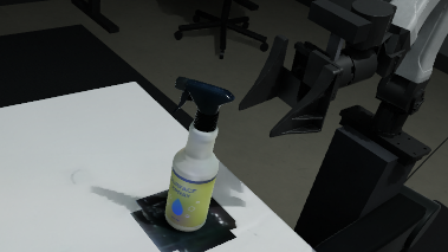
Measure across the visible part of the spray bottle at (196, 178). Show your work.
True span ≈ 6.6 cm
Edges: (171, 174), (215, 181)
Span in pixels = sqrt((215 - 171)^2 + (181 - 174)^2) = 45 px
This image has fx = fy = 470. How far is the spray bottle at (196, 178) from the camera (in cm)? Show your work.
Depth = focal length * true span / span in pixels = 470 * 6.6 / 45 = 68.9 cm
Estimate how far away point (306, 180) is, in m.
2.150
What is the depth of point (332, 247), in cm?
102.5
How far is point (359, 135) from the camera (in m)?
1.050
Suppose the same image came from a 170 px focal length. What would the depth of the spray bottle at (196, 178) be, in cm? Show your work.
Depth = focal length * true span / span in pixels = 170 * 6.6 / 45 = 24.9 cm
